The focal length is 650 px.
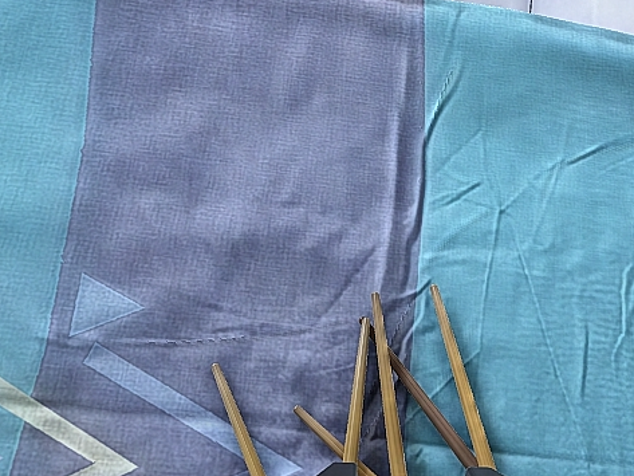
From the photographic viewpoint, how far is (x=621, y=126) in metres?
0.378

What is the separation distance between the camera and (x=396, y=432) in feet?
0.945

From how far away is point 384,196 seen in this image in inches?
13.99

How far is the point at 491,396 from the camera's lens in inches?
12.26

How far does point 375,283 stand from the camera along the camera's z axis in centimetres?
33.4

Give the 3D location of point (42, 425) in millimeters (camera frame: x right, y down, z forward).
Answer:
(-125, 87, 304)

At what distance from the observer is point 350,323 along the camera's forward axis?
32.6 cm

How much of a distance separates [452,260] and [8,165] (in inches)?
9.24

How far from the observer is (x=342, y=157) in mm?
366

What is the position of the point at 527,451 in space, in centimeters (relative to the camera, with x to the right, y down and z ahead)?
(10.2, 10.3, 29.9)

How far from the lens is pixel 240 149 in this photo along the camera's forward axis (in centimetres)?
36.5

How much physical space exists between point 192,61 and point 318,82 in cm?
7.1

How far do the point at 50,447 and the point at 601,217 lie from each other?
303 mm

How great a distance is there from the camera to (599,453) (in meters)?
0.300

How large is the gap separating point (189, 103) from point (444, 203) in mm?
150

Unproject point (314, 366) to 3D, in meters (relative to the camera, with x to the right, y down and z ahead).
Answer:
(0.000, 0.064, 0.317)

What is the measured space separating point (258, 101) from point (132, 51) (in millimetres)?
76

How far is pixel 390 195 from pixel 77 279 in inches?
6.51
